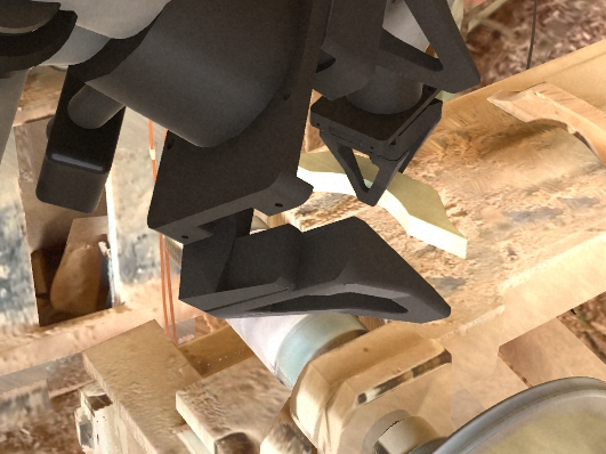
In this image, is the spot at pixel [460, 242] over 50 centimeters away from the camera?
A. Yes
B. No
Answer:
A
In this image, is the spot at pixel [183, 217] over 20 centimeters away from the camera?
A. No
B. Yes
Answer:
B
In this image, is the spot at pixel [187, 330] over 160 centimeters away from the camera?
A. No
B. Yes
Answer:
B
In this image, is the spot at pixel [147, 9] over 72 centimeters away from the camera?
A. No
B. Yes
Answer:
A
In this image, is the spot at pixel [34, 369] over 300 centimeters away from the camera?
A. No
B. Yes
Answer:
A
In this image, is the spot at pixel [255, 64] over 77 centimeters away from the camera?
A. Yes
B. No
Answer:
B
Distance between the spot at pixel [34, 369] and the spot at pixel [147, 9] please
A. 32 centimeters
B. 56 centimeters
C. 100 centimeters
D. 177 centimeters
Answer:
D
